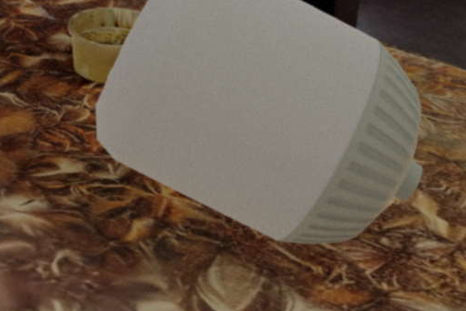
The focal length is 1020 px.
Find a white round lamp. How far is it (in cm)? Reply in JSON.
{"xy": [284, 100], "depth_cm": 51.0}
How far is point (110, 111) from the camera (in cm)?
52.2
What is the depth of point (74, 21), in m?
0.77
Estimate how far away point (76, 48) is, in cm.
75.3
